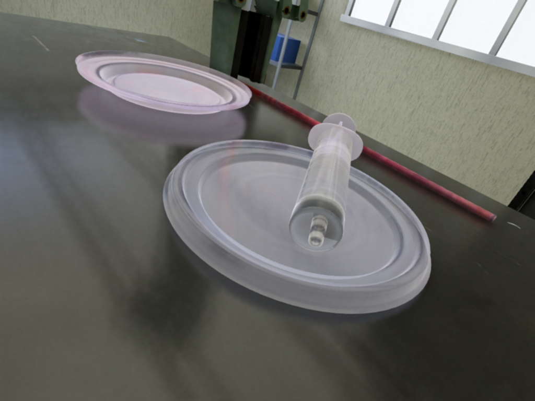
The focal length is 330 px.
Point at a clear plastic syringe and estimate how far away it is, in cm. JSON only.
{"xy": [339, 140], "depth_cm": 13.8}
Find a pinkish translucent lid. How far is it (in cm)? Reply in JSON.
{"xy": [206, 97], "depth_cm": 20.9}
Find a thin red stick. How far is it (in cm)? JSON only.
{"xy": [439, 191], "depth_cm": 17.3}
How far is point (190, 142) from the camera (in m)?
0.153
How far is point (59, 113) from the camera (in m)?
0.144
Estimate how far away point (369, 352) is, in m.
0.078
